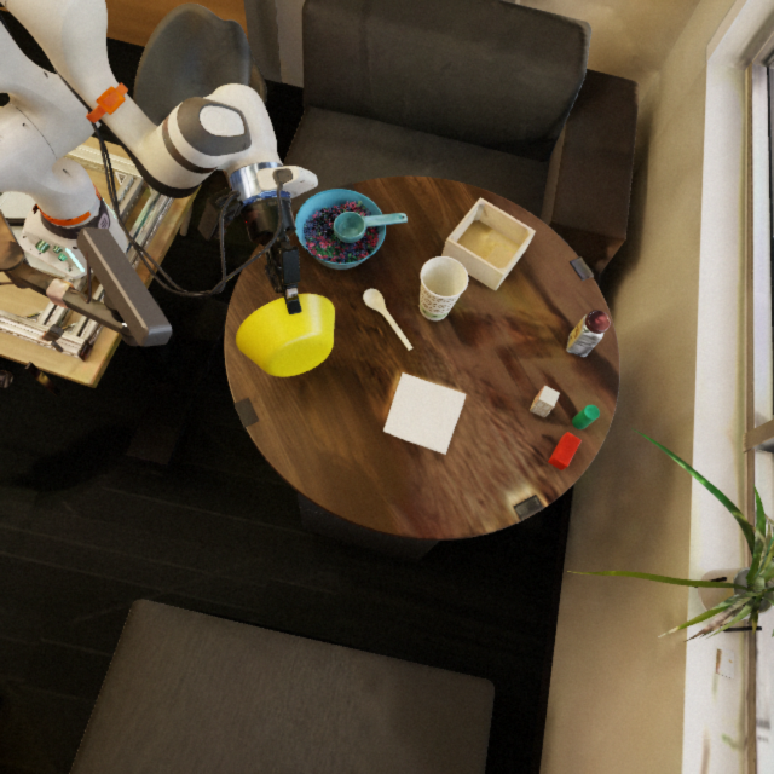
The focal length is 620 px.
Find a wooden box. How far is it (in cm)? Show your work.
Pixel: (480, 254)
Edges: (458, 223), (516, 262)
Size in pixels = √((516 − 458)² + (262 − 223)²) = 70 px
Actual size ≈ 13.7 cm
Distance from the camera = focal length × actual size / size in pixels = 620 × 13.7 / 70 = 121.3 cm
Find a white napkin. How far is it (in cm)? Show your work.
Pixel: (435, 411)
Edges: (392, 402), (455, 424)
Size in pixels = √((455 − 392)² + (424 − 402)²) = 67 px
Actual size ≈ 12.1 cm
Distance from the camera = focal length × actual size / size in pixels = 620 × 12.1 / 67 = 112.0 cm
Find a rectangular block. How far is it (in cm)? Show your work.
Pixel: (565, 443)
Edges: (556, 466), (573, 435)
Size in pixels = √((573 − 556)² + (466 − 435)²) = 35 px
Actual size ≈ 6.4 cm
Distance from the camera = focal length × actual size / size in pixels = 620 × 6.4 / 35 = 113.4 cm
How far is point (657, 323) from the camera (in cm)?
177.7
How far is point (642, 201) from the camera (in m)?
2.18
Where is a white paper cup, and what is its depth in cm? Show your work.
Pixel: (438, 273)
Edges: (443, 256), (443, 318)
Size in pixels = 318 − 256 = 62 px
Actual size ≈ 12.3 cm
Distance from the camera = focal length × actual size / size in pixels = 620 × 12.3 / 62 = 123.0 cm
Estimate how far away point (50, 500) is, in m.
2.02
